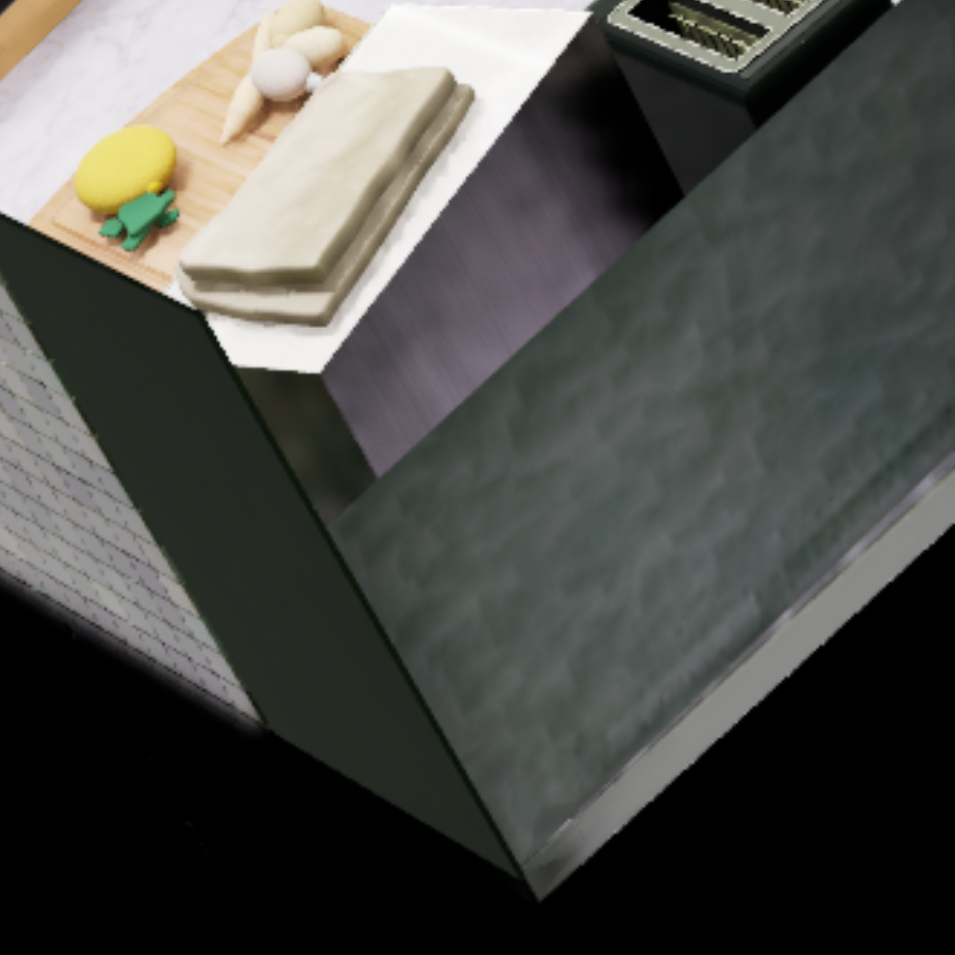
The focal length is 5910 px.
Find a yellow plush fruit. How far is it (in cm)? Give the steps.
Position in the image: (105, 175)
Edge pixels: (92, 210), (175, 159)
Size in pixels = √((175 − 92)² + (210 − 159)²) = 97 px
Physical size ≈ 7.4 cm
Distance = focal length × physical size / size in pixels = 5910 × 7.4 / 97 = 450.9 cm
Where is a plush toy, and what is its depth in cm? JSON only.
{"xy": [279, 39], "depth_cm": 453.8}
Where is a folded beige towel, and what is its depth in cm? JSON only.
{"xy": [366, 140], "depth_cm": 389.6}
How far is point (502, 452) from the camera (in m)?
3.64
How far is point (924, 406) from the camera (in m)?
3.84
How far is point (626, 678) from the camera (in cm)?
374.3
